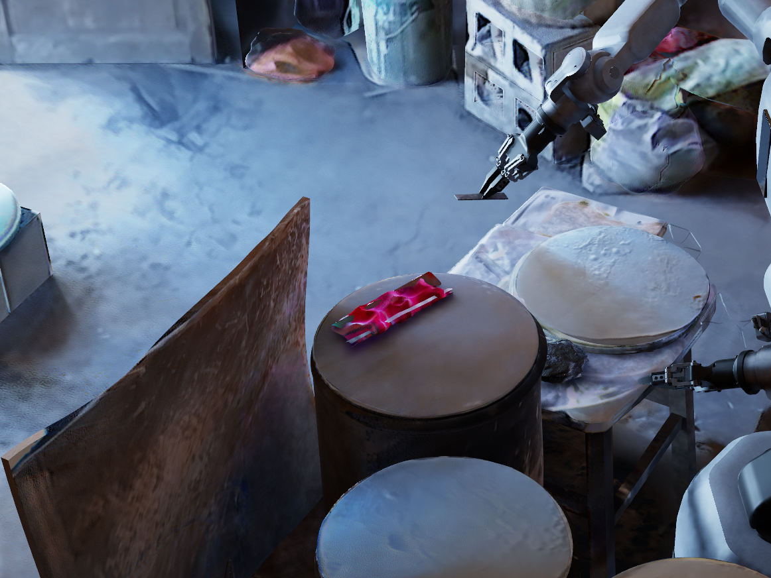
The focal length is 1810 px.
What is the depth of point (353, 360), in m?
3.039
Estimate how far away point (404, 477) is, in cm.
281.6
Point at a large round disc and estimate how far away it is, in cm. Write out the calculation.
Pixel: (649, 298)
Endpoints: (517, 273), (708, 297)
Span in pixels = √((708 - 517)² + (297 - 273)²) = 193 px
True span ≈ 38.2 cm
Depth = focal length · true span / span in pixels = 1810 · 38.2 / 193 = 358.2 cm
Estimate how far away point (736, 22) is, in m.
3.212
